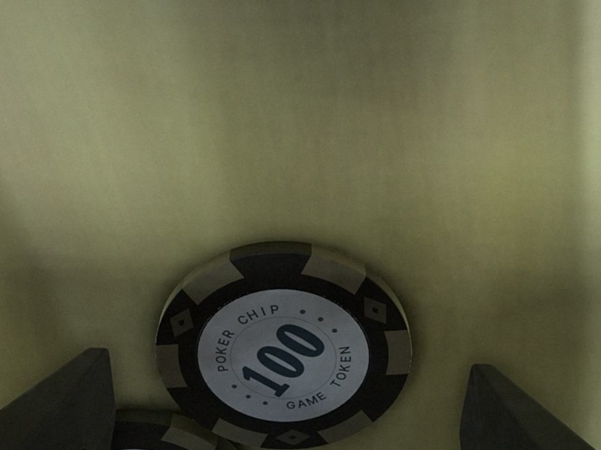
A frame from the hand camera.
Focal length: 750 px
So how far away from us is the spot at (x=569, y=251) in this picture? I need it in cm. Depth: 11.1 cm.
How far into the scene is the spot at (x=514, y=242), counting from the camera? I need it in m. Looks like 0.111 m.
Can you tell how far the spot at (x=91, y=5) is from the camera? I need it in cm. Maybe 9.3 cm.
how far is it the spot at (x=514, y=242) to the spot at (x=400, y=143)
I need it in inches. About 0.9 in apart.
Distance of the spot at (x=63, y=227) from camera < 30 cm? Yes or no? Yes
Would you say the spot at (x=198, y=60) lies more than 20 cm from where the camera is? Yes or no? No
